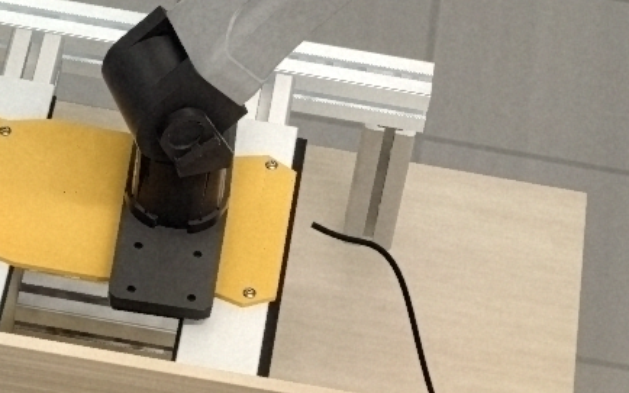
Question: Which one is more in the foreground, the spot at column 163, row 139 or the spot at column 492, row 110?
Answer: spot at column 163, row 139

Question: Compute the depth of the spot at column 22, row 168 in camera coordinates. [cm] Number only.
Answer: 214

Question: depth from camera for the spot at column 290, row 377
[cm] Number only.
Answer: 234

